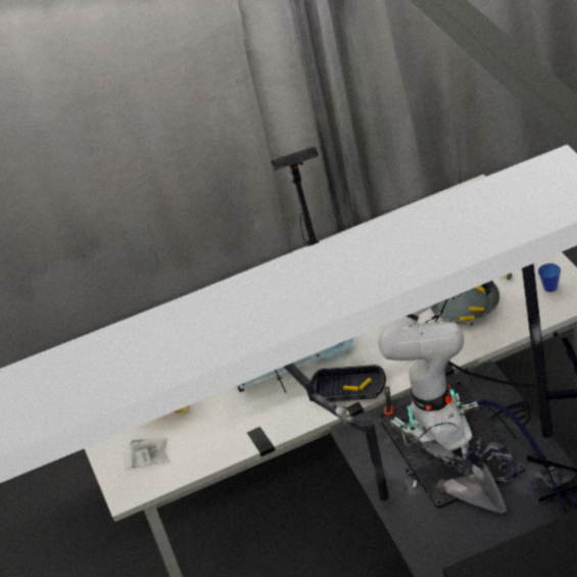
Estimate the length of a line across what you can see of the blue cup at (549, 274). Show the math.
True span ≈ 10.1 cm
Opposite edges: (549, 263), (549, 291)
Span in pixels = 291 - 263 = 28 px
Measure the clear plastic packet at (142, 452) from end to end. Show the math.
True span ≈ 13.5 cm
Opposite edges: (125, 454), (165, 450)
Span in pixels = √((165 - 125)² + (454 - 450)²) = 40 px
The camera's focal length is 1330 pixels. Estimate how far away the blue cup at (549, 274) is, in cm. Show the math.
Distance from the camera = focal length · true span / span in pixels = 1330 · 10.1 / 28 = 479.8 cm
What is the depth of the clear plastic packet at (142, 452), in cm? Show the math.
Distance from the camera = focal length · true span / span in pixels = 1330 · 13.5 / 40 = 448.9 cm
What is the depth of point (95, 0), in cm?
472.2
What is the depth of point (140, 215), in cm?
530.3
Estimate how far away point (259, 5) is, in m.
4.930
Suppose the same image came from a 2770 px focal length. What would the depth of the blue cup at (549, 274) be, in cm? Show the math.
Distance from the camera = focal length · true span / span in pixels = 2770 · 10.1 / 28 = 999.2 cm
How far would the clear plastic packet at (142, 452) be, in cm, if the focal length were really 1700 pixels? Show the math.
Distance from the camera = focal length · true span / span in pixels = 1700 · 13.5 / 40 = 573.8 cm
